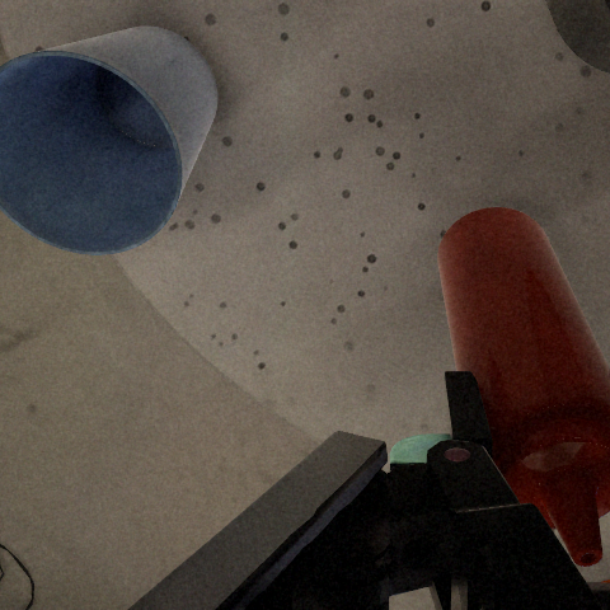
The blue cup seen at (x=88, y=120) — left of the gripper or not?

Yes.

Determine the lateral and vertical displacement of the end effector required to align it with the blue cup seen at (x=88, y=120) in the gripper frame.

Move the gripper 126mm left and 57mm up.

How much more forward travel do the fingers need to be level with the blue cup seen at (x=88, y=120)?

It's 67mm.

